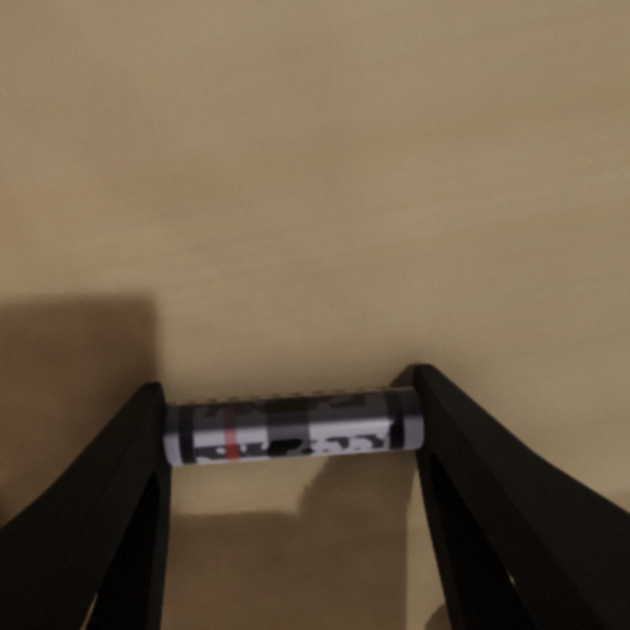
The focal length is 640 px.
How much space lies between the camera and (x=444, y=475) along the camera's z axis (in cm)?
10.4

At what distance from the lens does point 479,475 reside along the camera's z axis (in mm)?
80

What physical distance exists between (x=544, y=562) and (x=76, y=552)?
4.7 cm

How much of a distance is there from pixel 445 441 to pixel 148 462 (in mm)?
44

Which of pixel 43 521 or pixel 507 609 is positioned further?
pixel 507 609

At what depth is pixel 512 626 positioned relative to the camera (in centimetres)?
9.3

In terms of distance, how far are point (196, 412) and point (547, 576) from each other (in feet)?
0.201

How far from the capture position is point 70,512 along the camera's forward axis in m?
0.072

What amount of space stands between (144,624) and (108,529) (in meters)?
0.024

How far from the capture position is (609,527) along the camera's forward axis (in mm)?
66

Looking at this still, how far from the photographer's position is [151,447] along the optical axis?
0.099m

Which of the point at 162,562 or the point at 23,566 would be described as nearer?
the point at 23,566

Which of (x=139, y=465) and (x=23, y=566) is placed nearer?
(x=23, y=566)

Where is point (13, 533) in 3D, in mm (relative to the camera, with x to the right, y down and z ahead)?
(-32, 23, 68)

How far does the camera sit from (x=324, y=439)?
10.6 centimetres

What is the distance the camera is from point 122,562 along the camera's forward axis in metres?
0.097

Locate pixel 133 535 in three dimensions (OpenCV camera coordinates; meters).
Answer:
(-0.028, 0.034, 0.099)

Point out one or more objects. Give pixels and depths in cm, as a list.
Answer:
- battery [345,432]: 10.6 cm
